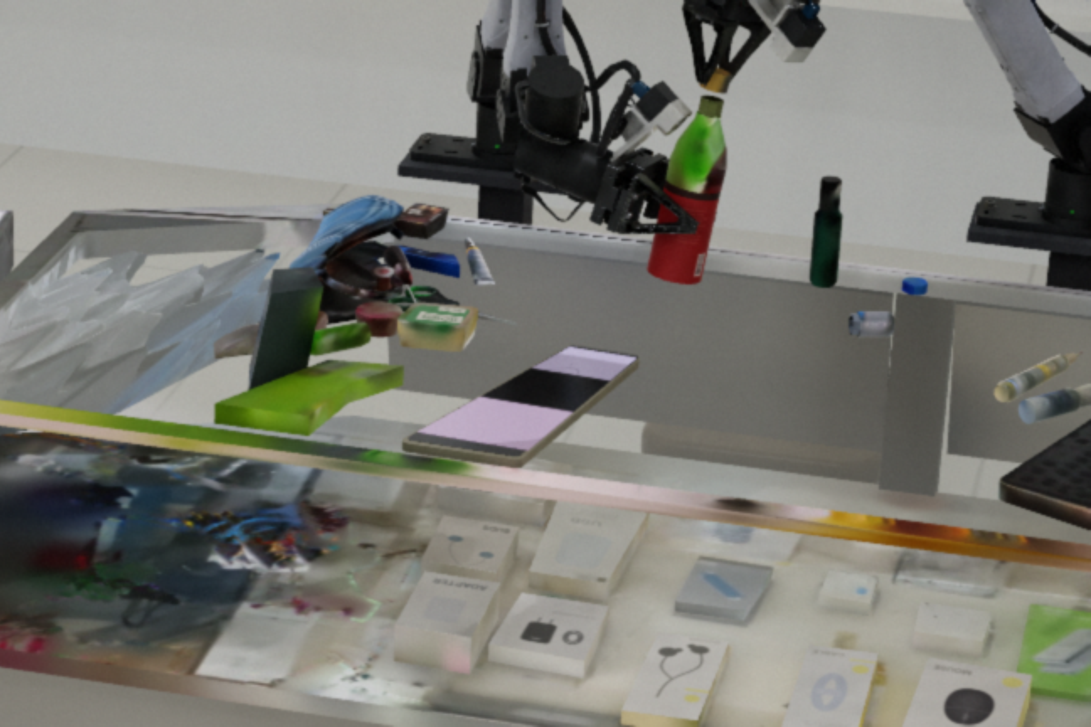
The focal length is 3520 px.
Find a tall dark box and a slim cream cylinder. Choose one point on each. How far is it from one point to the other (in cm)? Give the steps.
Tall dark box: at (288, 354), depth ≈ 324.1 cm
Slim cream cylinder: at (1044, 372), depth ≈ 332.3 cm
Offset in the image plane ≈ 71.1 cm
Depth offset = 332.3 − 324.1 = 8.2 cm
Straight-line distance = √(offset in the image plane² + depth offset²) = √(71.1² + 8.2²) = 71.6 cm
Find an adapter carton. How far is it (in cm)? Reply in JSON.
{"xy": [435, 610], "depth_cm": 333.3}
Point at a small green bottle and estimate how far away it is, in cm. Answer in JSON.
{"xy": [352, 330], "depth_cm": 334.2}
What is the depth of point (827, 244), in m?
3.528
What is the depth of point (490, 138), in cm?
382.0
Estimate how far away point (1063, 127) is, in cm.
363.9
